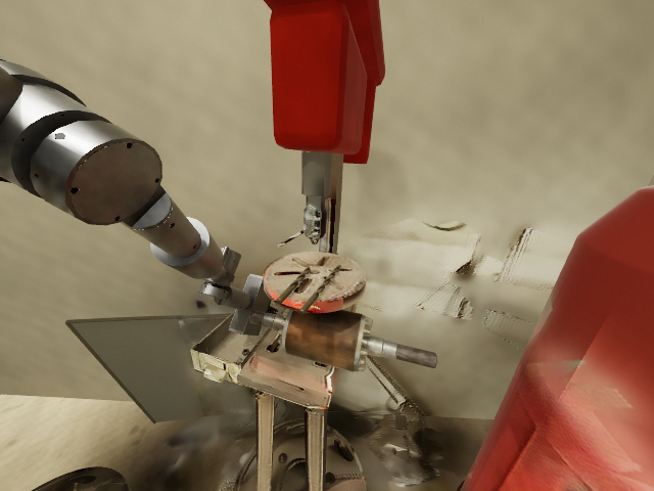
**How much extra distance from the camera does the metal stand @ <263, 390> have compared with the surface at <568, 303>?**
It's 0.105 metres farther away.

**In the actual world, the brown motor rotor @ <339, 339> is how far from the metal stand @ <263, 390>?**
0.192 metres or so.

**Could you estimate how far the brown motor rotor @ <339, 339> is from the camera?**
Estimated at 0.401 metres.

